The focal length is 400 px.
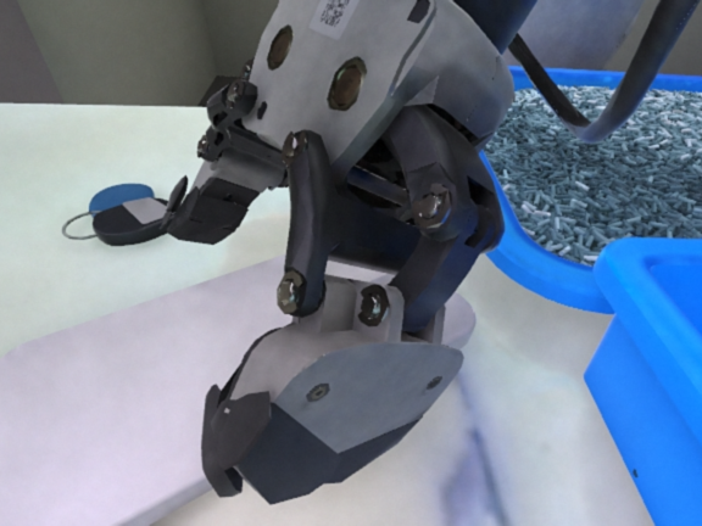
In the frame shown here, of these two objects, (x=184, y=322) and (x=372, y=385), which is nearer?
(x=372, y=385)

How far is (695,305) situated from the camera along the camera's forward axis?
12.9 centimetres

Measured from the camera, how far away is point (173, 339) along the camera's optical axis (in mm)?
153

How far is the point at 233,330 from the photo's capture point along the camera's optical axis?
156 mm

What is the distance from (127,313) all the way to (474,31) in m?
0.155

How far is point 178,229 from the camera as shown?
172 millimetres

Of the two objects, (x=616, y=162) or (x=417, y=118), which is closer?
(x=417, y=118)

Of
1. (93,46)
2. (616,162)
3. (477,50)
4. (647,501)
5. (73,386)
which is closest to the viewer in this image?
(477,50)

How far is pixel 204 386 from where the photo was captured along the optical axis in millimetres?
138

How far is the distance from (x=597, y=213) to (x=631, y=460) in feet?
0.449

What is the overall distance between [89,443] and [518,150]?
0.917 feet

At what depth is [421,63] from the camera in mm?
77

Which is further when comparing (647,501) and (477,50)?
(647,501)

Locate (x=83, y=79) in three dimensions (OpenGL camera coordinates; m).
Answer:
(-0.795, 0.548, -1.245)

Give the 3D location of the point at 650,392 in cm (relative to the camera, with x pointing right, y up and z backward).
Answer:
(9.0, -3.9, -11.4)

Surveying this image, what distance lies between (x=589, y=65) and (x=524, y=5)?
42.6 cm

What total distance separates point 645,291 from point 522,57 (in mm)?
101

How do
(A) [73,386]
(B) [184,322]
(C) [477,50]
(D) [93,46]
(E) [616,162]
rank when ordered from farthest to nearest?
(D) [93,46] > (E) [616,162] > (B) [184,322] > (A) [73,386] > (C) [477,50]

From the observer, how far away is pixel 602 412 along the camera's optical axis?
0.456 ft

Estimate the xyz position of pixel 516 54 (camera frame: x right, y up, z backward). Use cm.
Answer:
(6.6, 8.3, -15.4)

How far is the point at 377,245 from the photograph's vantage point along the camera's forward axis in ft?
0.300

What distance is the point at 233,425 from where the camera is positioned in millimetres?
77

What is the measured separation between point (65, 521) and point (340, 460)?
0.243ft
